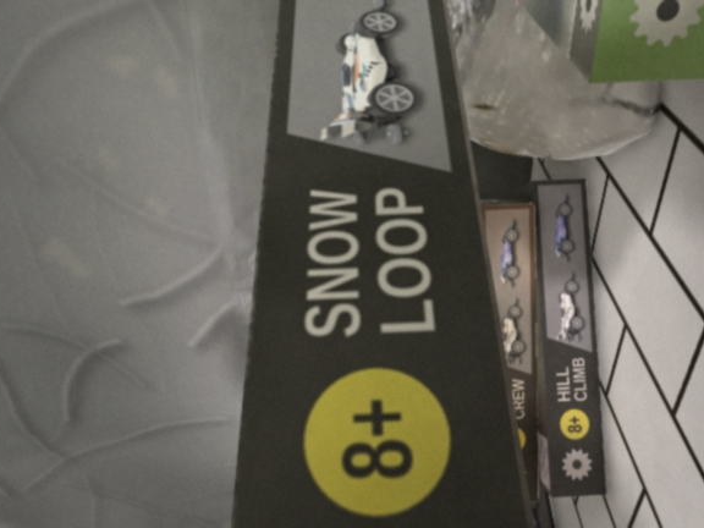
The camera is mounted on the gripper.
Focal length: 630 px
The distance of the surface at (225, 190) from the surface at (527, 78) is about thirty centimetres.
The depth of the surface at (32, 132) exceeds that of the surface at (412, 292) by fifty centimetres.
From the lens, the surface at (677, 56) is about twenty centimetres away.
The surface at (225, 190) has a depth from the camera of fifty-nine centimetres.
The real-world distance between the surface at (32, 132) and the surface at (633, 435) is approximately fifty-six centimetres.
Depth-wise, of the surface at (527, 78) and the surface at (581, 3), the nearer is the surface at (581, 3).
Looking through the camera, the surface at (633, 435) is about thirty-nine centimetres away.
